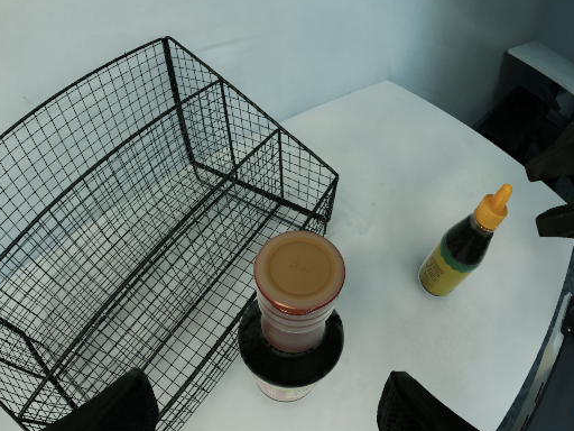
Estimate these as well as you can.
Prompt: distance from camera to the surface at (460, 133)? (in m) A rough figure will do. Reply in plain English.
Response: Looks like 0.59 m.

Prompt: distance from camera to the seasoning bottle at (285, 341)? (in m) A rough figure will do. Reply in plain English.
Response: Looks like 0.13 m.

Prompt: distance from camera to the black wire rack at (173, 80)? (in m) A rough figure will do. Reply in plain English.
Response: Looks like 0.33 m.

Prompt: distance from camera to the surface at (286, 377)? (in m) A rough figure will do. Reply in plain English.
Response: Looks like 0.14 m.

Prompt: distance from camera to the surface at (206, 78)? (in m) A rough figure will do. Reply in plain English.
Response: Looks like 0.41 m.

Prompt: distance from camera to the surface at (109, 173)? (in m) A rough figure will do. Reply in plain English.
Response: Looks like 0.39 m.

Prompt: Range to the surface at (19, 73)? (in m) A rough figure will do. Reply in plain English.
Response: Somewhere near 0.21 m.

